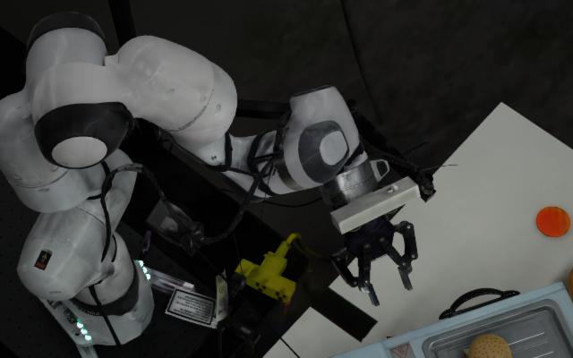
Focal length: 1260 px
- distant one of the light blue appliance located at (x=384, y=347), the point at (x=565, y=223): the point at (x=565, y=223)
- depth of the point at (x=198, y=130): 1.67 m
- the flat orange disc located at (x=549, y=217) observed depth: 2.29 m
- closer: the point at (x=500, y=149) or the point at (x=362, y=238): the point at (x=362, y=238)
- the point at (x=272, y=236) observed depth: 2.30 m
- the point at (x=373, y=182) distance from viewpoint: 1.93 m
